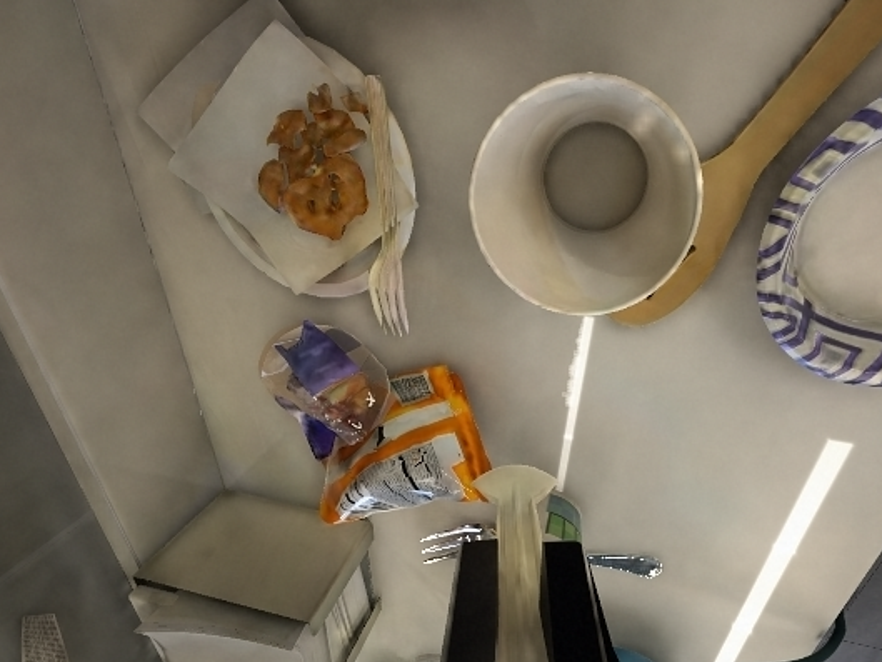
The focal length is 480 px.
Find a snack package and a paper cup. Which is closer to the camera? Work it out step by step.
Snack package: pixel (315, 382), depth: about 35.0 cm
Paper cup: pixel (552, 140), depth: about 26.3 cm
Compare the depths: 26.3 < 35.0
Closer to the camera: paper cup
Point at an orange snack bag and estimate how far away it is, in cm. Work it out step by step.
Pixel: (441, 449)
Opposite edges: (336, 452), (478, 432)
Apparent span = sqrt((478 - 336)^2 + (452 - 432)^2) = 143 px
Real span: about 10.8 cm
Distance = focal length * real span / apparent span = 480 * 10.8 / 143 = 36.3 cm
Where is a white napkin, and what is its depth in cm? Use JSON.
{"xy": [234, 119], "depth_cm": 28.1}
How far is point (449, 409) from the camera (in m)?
0.360
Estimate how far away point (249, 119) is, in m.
0.284
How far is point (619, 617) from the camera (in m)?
0.471
